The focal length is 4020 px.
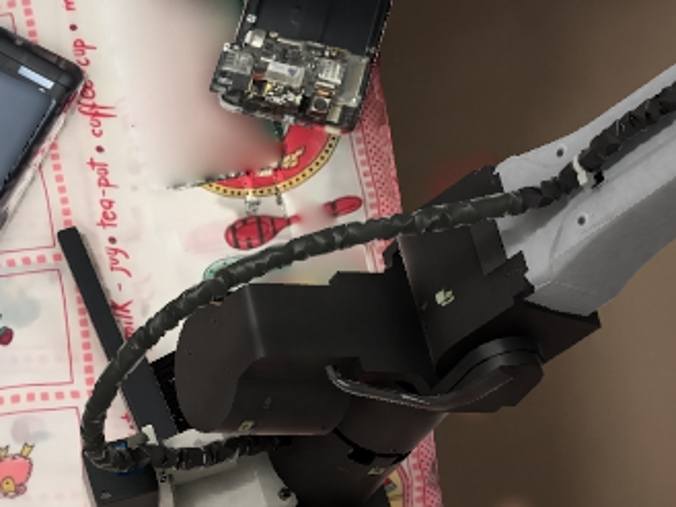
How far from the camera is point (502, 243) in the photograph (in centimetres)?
168.8

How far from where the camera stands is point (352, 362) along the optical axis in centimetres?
172.3

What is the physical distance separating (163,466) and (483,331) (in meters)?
0.17

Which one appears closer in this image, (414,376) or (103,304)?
(414,376)

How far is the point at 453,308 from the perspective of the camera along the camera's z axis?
1.70m

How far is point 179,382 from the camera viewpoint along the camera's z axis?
5.752 feet

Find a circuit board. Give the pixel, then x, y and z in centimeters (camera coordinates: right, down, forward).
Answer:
(274,66), at (-3.3, -9.6, 205.9)

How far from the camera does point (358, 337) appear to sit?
172.5 centimetres

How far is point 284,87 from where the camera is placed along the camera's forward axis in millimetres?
2053

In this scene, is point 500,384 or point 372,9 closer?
point 500,384

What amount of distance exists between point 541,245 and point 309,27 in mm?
431

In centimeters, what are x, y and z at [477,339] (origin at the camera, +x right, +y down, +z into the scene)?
(5.9, 3.6, 169.8)

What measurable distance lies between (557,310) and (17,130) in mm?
436

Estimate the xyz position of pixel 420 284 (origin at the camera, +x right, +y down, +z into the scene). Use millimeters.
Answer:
(35, 13, 1719)

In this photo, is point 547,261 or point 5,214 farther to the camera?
point 5,214

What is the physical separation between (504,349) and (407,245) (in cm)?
6.7

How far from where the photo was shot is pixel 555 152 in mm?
1678

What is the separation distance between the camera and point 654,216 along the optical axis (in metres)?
1.66
